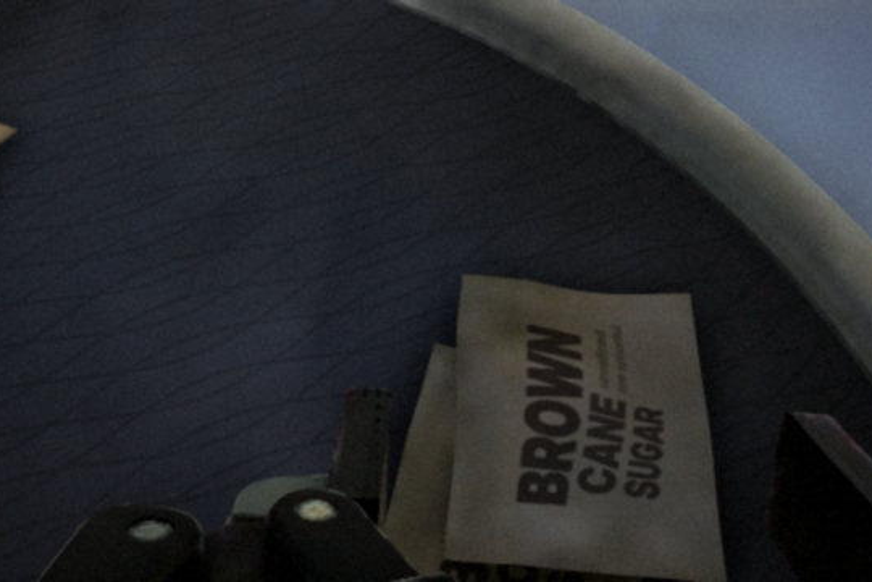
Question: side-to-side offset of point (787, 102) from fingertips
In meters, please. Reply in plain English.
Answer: The sideways correction needed to align the end effector with point (787, 102) is 0.075 m to the right.

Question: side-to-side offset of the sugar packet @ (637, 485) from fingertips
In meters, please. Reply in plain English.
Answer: The sideways correction needed to align the end effector with the sugar packet @ (637, 485) is 0.014 m to the right.

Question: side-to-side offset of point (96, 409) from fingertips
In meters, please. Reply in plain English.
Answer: The sideways correction needed to align the end effector with point (96, 409) is 0.092 m to the left.

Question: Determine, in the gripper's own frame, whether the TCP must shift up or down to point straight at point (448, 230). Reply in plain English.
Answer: To aim directly at point (448, 230), the end effector must shift, in its own frame, up.

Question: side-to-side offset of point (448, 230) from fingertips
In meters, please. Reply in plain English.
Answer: The sideways correction needed to align the end effector with point (448, 230) is 0.020 m to the left.

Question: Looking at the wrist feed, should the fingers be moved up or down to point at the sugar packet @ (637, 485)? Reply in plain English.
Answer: From the wrist cam's viewpoint, getting the tool on the sugar packet @ (637, 485) means going down.

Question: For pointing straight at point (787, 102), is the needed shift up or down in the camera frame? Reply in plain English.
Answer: To point right at point (787, 102), the image-frame shift for the gripper is up.

